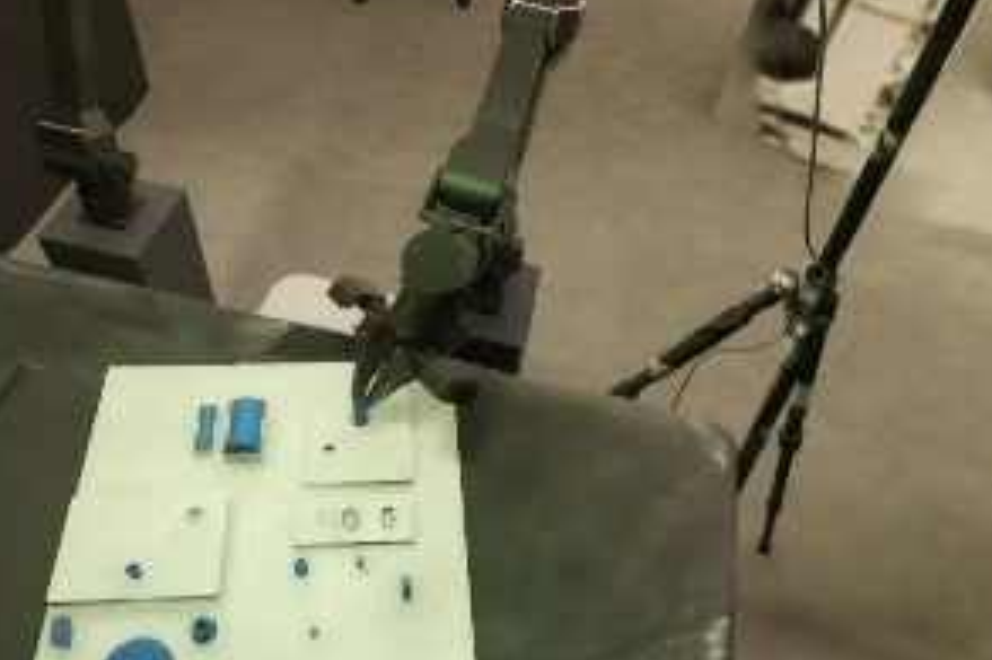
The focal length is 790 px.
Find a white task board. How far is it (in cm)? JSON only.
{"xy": [208, 499], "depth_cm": 78.3}
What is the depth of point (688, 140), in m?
2.447
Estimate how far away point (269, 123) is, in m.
2.388
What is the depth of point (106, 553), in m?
0.743
